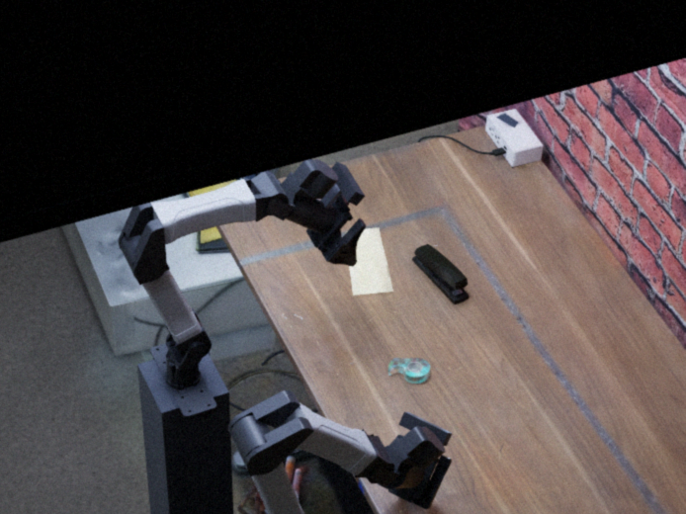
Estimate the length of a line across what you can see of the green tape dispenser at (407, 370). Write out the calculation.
Real size: about 8.1 cm
Endpoints: (388, 370), (429, 370)
Apparent size = 429 - 388 = 41 px
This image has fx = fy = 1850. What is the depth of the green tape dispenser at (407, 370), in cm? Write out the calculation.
Distance from the camera = focal length * real size / apparent size = 1850 * 8.1 / 41 = 365.5 cm
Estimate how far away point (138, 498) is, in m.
4.54
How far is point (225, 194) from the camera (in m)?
3.34
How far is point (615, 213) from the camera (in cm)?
383.8
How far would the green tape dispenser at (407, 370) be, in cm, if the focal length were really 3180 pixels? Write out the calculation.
Distance from the camera = focal length * real size / apparent size = 3180 * 8.1 / 41 = 628.2 cm
